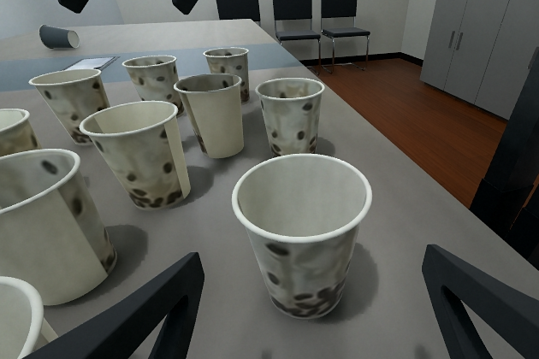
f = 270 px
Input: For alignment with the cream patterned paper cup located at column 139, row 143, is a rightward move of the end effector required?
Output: No
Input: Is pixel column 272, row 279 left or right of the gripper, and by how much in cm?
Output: Left by 2.3 cm
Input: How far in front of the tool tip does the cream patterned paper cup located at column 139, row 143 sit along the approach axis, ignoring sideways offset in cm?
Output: Approximately 14.1 cm
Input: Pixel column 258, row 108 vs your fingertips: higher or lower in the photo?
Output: Higher
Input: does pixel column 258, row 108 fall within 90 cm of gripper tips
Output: Yes
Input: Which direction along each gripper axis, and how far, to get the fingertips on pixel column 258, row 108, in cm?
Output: Left by 8.3 cm, down by 5.1 cm, forward by 42.7 cm
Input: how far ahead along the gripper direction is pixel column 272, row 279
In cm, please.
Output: Approximately 3.5 cm
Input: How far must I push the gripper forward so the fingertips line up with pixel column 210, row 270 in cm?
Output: Approximately 8.0 cm
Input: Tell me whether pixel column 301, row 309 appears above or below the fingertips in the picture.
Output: Below
